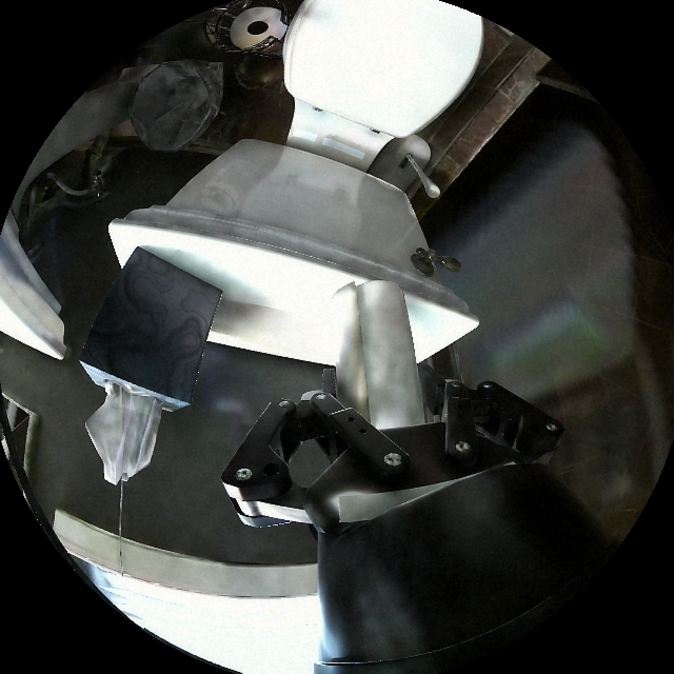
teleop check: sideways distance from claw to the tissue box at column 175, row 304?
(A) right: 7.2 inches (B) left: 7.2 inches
(B)
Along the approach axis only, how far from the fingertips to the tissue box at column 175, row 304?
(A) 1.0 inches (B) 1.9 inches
(B)
